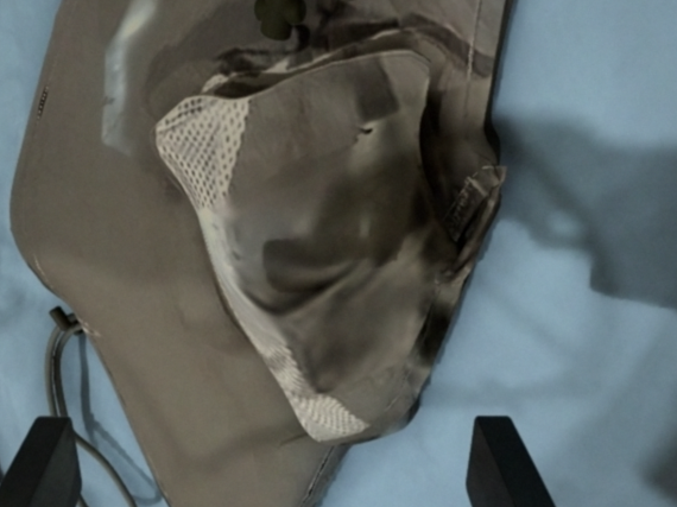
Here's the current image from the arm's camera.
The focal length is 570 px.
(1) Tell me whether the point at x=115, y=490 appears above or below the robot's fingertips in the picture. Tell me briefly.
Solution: In the picture, the point at x=115, y=490 is below the robot's fingertips.
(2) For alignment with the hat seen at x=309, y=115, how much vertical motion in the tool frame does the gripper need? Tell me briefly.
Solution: Roughly 0.06m up.
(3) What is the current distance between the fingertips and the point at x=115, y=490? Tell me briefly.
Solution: Approximately 0.28m.
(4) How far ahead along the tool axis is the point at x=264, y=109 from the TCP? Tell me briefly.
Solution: 0.06m in the pointing direction.
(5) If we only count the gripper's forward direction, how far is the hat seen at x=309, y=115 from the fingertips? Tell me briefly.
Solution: I'd say 0.05m.
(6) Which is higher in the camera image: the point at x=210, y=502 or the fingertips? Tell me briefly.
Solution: In the camera image, the fingertips appear higher than the point at x=210, y=502.
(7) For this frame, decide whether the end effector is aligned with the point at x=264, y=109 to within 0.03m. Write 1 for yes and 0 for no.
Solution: 0
